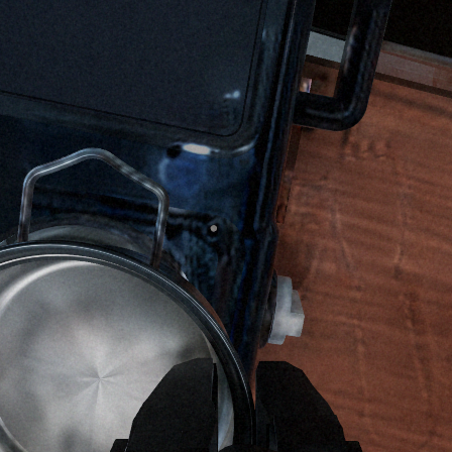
Input: Left or right of the claw is the stove knob at pixel x=285, y=322?
(A) right (B) left
Output: A
Input: If the end effector travels 20 millimetres straight along where it's pointed, does it stop short of the stove knob at pixel x=285, y=322?
(A) Yes (B) No
Output: A
